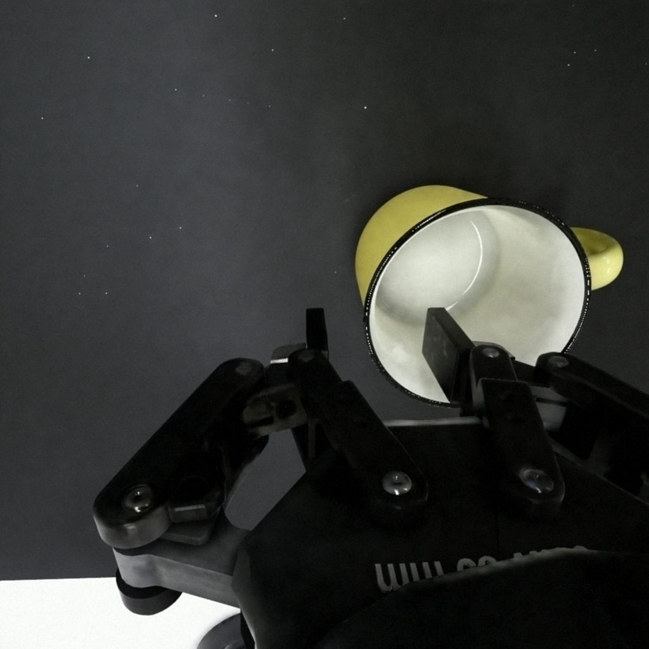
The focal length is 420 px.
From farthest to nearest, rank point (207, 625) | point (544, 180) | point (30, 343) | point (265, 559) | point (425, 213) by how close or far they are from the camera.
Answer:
point (207, 625) → point (30, 343) → point (544, 180) → point (425, 213) → point (265, 559)

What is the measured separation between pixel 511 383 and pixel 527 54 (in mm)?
193

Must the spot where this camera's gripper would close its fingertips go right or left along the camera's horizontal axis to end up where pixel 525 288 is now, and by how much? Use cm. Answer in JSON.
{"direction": "right", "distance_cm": 8.3}

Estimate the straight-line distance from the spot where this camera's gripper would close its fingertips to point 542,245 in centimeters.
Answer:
8.5

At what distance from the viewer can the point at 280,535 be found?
75 millimetres

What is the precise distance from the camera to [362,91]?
0.218 metres

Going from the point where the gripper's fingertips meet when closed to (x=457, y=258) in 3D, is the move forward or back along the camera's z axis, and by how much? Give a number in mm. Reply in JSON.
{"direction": "forward", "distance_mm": 74}

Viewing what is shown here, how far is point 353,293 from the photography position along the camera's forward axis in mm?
265

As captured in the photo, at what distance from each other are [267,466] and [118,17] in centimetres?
28.5

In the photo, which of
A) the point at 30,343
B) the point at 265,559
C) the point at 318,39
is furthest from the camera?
the point at 30,343

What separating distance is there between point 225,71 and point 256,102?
0.066 ft

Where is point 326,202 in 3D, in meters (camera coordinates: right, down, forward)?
(0.001, -0.069, 0.241)

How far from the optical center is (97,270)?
25.1cm

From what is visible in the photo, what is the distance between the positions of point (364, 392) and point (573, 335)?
0.145 meters

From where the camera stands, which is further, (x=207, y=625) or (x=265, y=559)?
(x=207, y=625)

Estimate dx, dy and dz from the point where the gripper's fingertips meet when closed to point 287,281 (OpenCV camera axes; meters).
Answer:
(-0.043, -0.028, 0.083)

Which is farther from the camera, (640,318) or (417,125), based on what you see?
(640,318)

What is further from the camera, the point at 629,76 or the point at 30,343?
the point at 30,343

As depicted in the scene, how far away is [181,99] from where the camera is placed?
0.705ft

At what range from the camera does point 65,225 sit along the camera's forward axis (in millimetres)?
239

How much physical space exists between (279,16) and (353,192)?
0.089 m

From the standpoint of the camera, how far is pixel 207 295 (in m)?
0.261

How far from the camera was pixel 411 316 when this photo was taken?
263 mm

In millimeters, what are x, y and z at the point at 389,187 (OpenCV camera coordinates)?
(37, -77, 239)

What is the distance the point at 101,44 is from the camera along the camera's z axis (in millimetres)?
203

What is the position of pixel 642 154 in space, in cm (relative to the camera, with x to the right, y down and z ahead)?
(17.8, -9.5, 23.8)

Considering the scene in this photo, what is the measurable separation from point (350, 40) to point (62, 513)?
38.2cm
